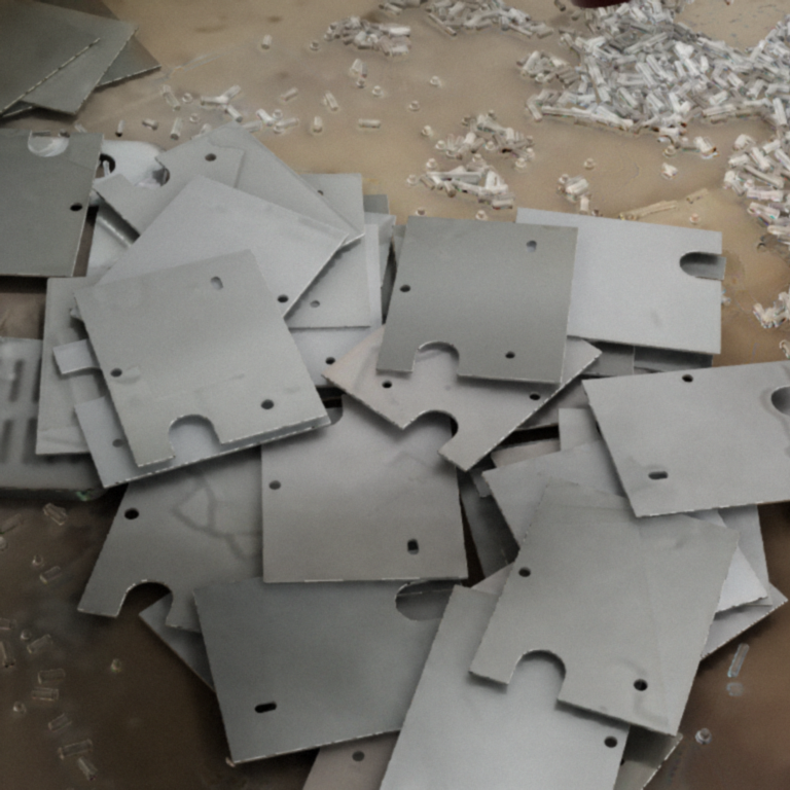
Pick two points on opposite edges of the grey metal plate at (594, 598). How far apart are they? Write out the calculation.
Actual span: about 5.9 cm
Edge pixels: (509, 572), (707, 634)
Span in the image = sqrt((707 - 509)^2 + (634 - 572)^2) = 207 px
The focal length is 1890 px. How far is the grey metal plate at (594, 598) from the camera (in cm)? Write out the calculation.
Distance from the camera = focal length * actual span / span in the image = 1890 * 5.9 / 207 = 53.9 cm
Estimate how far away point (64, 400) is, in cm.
58.1
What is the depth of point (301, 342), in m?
0.609
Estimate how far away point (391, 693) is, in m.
0.519
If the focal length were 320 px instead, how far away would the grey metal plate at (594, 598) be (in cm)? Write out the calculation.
Distance from the camera = focal length * actual span / span in the image = 320 * 5.9 / 207 = 9.1 cm
